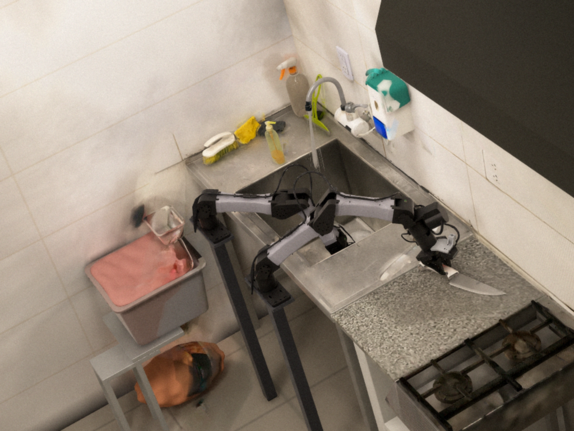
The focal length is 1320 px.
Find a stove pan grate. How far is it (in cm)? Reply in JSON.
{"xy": [567, 340], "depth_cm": 382.2}
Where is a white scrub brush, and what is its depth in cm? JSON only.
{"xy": [216, 152], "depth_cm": 496.3}
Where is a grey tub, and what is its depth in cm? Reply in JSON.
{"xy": [171, 296], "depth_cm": 484.1}
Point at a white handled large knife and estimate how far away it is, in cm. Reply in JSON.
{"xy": [468, 285], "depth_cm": 411.3}
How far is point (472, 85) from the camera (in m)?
2.87
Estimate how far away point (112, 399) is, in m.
4.91
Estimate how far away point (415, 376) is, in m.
3.89
